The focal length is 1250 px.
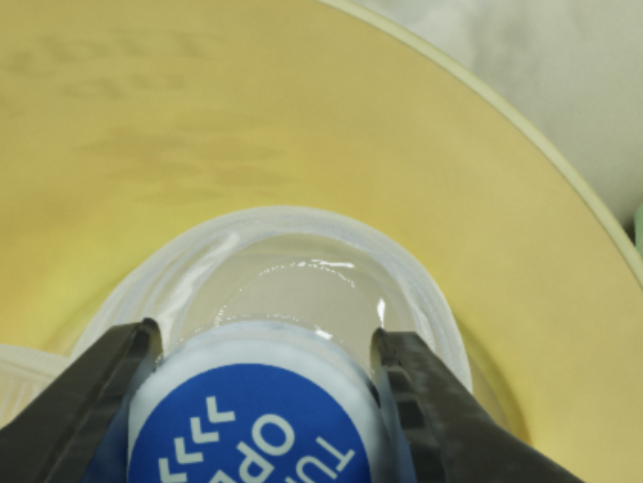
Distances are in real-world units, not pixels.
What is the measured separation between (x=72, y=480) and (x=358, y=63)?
0.159 m

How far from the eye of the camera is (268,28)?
0.816 feet

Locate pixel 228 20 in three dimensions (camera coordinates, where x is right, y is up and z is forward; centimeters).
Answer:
(-1.9, 4.4, 25.1)

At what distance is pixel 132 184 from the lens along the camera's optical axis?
1.249 ft

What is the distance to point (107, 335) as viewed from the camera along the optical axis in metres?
0.144

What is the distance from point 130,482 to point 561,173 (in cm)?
11.3

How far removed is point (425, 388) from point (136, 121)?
21.5cm

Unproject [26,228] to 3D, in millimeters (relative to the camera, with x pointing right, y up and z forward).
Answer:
(-90, 4, 380)

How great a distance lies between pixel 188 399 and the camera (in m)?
0.126

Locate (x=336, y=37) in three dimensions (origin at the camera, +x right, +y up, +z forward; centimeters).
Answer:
(0.3, 3.9, 23.8)

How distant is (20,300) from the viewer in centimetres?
42.2

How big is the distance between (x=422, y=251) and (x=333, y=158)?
0.069m

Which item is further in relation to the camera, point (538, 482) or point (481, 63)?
point (481, 63)

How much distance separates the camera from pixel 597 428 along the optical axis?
31.3 cm

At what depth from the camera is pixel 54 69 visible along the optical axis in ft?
0.934

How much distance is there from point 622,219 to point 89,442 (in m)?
0.372

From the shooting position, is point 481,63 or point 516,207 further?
point 481,63

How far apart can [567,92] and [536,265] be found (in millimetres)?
195

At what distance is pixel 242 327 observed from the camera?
141mm

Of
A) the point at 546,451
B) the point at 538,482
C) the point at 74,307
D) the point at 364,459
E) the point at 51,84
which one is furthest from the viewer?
the point at 74,307

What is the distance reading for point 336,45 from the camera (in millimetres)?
242

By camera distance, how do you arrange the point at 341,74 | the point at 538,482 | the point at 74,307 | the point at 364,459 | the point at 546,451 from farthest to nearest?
the point at 74,307, the point at 546,451, the point at 341,74, the point at 364,459, the point at 538,482

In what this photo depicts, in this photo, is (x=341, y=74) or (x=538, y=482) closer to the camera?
(x=538, y=482)
